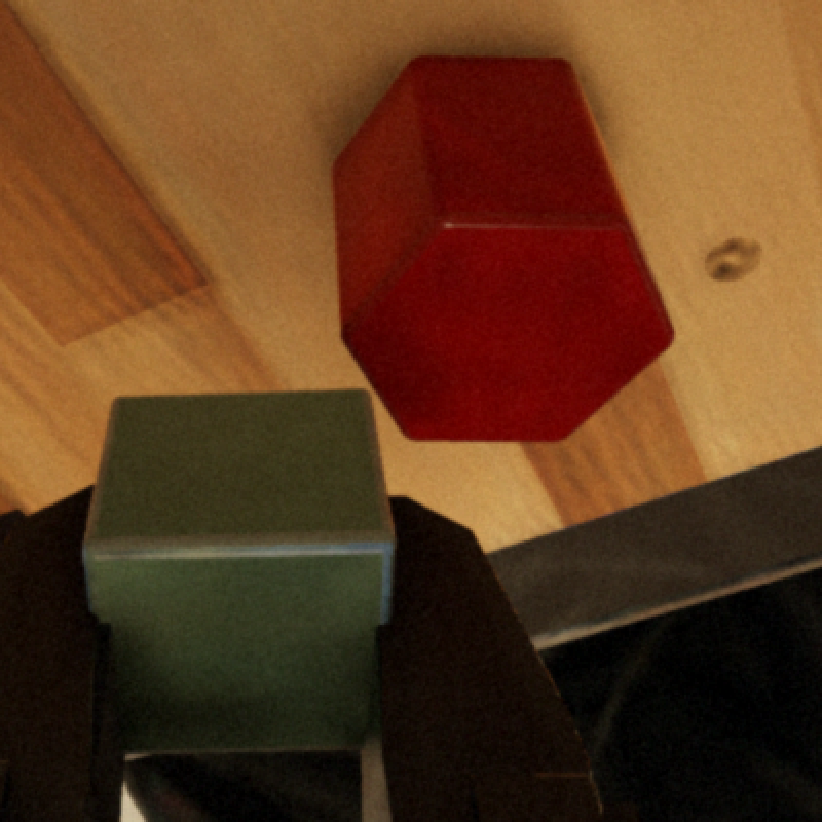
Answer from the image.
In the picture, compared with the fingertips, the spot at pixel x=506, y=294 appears higher.
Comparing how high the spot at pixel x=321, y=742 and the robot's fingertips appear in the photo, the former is lower.
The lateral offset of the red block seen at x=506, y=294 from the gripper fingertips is 3.2 cm to the right.
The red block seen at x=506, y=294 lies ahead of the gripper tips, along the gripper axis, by 2.6 cm.
